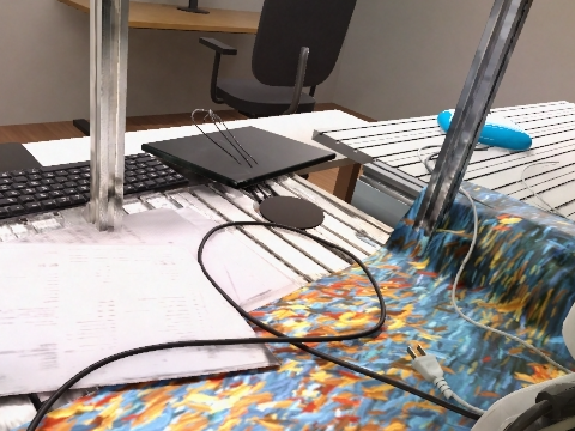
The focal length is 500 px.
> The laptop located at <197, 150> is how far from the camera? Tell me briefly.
869 millimetres.
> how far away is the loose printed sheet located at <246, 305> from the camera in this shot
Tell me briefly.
It's roughly 526 millimetres from the lens.
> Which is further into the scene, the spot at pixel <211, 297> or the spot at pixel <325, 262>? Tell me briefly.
the spot at pixel <325, 262>
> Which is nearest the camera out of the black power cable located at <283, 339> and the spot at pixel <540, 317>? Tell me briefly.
The black power cable located at <283, 339>, by the look of it.
